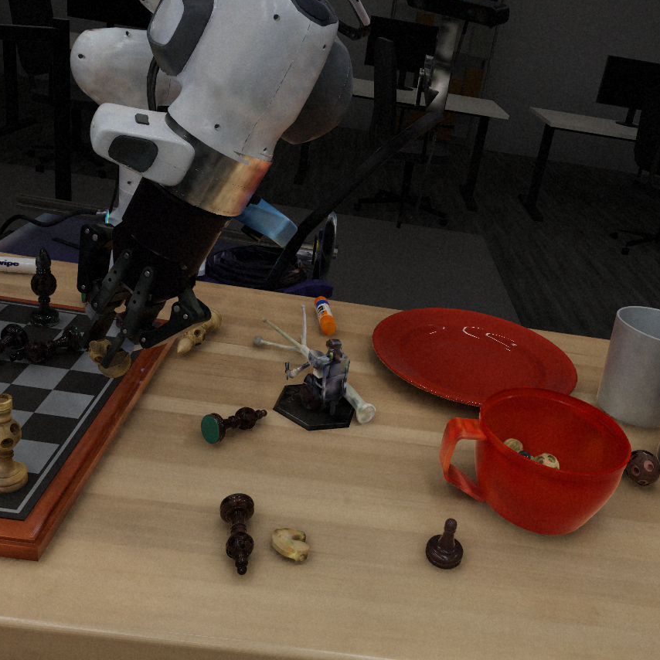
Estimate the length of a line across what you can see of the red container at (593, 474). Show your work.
Actual size: about 12.8 cm
Edges: (479, 416), (607, 500)
Size in the image = sqrt((607 - 479)^2 + (500 - 416)^2) = 153 px
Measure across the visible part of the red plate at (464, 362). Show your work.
Actual size: about 25.6 cm
Edges: (372, 333), (576, 384)
Size in the image = sqrt((576 - 372)^2 + (384 - 333)^2) = 210 px
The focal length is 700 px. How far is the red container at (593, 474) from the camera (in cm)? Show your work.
Depth = focal length * actual size / size in the image = 700 * 12.8 / 153 = 58.6 cm
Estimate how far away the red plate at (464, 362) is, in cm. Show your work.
Depth = focal length * actual size / size in the image = 700 * 25.6 / 210 = 85.3 cm
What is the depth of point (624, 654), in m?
0.515
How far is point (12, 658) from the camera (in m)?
0.473
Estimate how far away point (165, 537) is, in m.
0.550
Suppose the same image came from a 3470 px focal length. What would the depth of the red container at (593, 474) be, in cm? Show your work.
Depth = focal length * actual size / size in the image = 3470 * 12.8 / 153 = 290.3 cm
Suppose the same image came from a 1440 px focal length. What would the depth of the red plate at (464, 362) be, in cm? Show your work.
Depth = focal length * actual size / size in the image = 1440 * 25.6 / 210 = 175.5 cm
